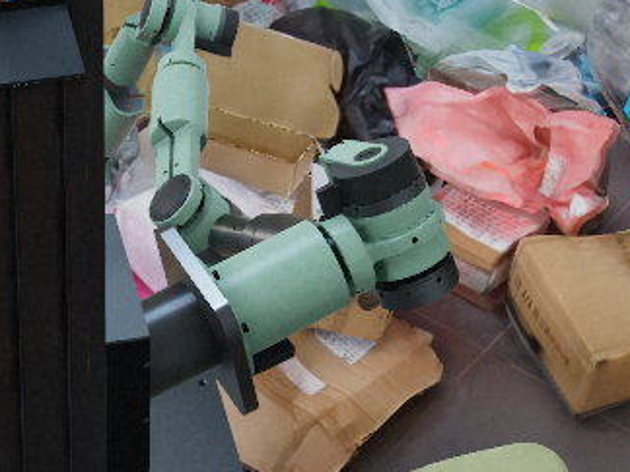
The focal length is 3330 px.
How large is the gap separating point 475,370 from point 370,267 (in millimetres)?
868

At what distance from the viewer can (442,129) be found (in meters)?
4.105

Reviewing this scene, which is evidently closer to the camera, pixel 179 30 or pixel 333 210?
pixel 333 210

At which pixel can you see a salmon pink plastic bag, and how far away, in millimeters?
(506, 154), 4104 millimeters

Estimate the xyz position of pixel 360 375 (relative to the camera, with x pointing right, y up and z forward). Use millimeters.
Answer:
(55, -168, 3992)

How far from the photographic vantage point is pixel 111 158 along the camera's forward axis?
155.21 inches

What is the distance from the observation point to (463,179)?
4.051 meters

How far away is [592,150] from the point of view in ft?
13.153

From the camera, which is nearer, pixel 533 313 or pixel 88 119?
pixel 88 119

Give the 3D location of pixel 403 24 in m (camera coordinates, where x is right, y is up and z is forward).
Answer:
(0.112, 0.270, 4.234)

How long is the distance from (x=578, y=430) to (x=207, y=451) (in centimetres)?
67.9

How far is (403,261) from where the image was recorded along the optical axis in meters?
3.213

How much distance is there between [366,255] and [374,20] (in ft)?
3.627

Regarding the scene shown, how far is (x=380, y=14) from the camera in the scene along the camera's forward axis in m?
4.253

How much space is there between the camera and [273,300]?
316.9 centimetres

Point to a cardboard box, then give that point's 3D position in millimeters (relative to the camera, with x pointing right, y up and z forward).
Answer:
(595,325), at (334, -107, 3962)

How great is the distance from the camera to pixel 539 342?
13.209ft

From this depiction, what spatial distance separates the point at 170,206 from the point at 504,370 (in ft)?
2.207
